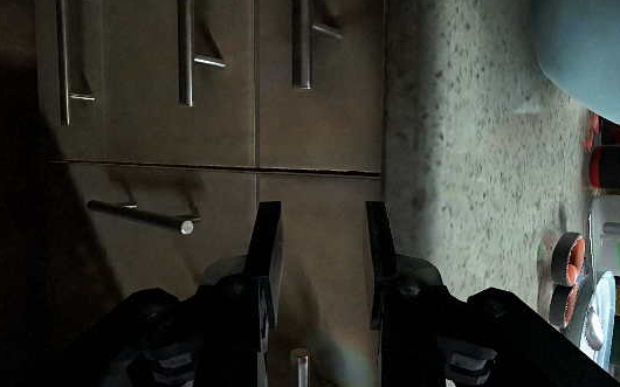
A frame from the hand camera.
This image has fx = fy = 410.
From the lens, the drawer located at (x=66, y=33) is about 0.510 meters away.
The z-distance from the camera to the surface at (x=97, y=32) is 0.519 meters.
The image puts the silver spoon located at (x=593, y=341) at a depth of 0.417 meters.
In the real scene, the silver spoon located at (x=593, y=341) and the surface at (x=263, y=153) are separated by 0.390 meters, point to point.
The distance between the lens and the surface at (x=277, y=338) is 0.313 meters.
